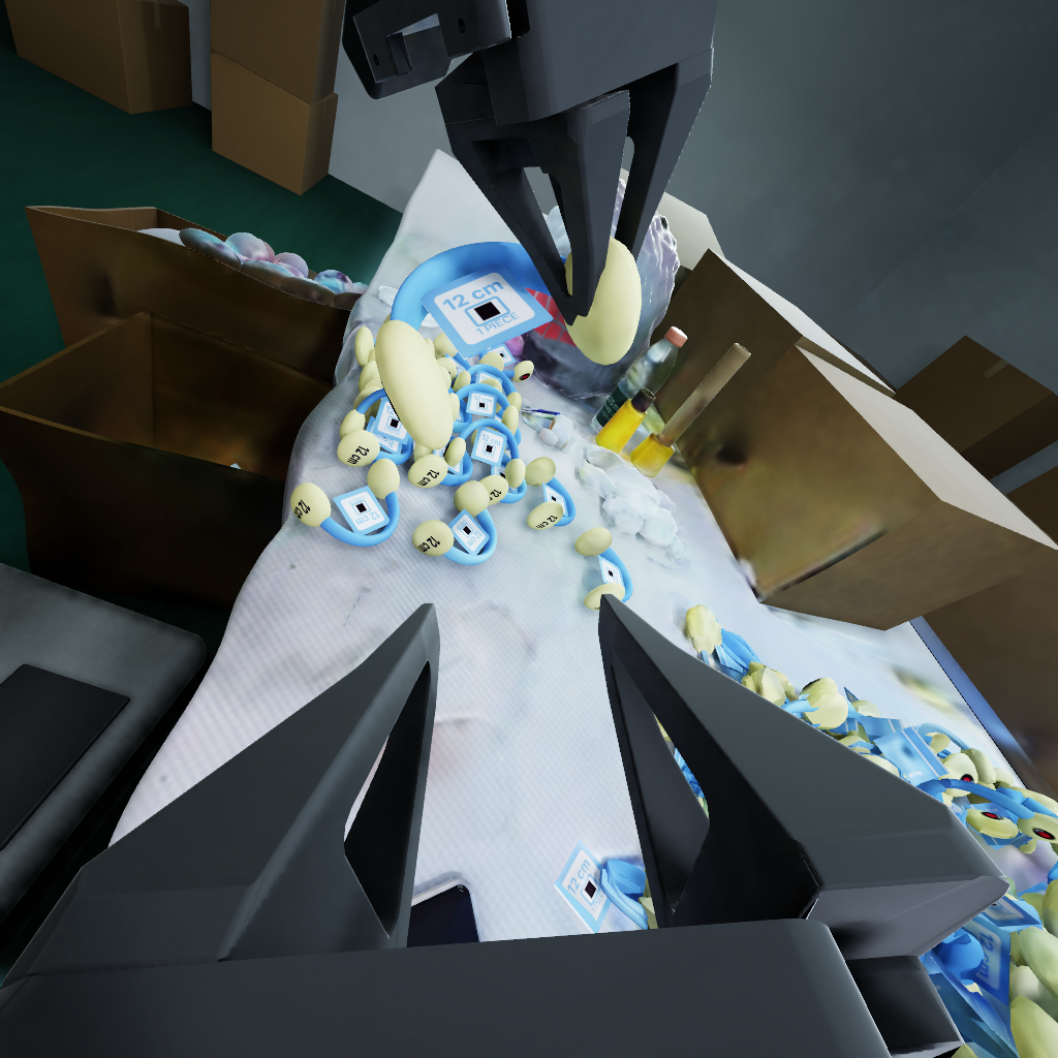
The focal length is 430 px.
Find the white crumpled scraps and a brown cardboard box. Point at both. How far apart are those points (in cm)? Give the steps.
White crumpled scraps: pixel (634, 503), depth ≈ 68.6 cm
Brown cardboard box: pixel (871, 492), depth ≈ 62.4 cm
Difference in the image plane ≈ 32.5 cm
Depth difference = 68.6 − 62.4 = 6.2 cm
Total distance = √(difference in the image plane² + depth difference²) = √(32.5² + 6.2²) = 33.1 cm
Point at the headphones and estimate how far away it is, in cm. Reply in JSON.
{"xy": [553, 506], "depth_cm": 55.1}
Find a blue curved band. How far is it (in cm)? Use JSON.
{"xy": [493, 298], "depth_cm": 18.8}
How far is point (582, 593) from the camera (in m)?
0.552
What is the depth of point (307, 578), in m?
0.398
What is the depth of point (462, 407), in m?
0.656
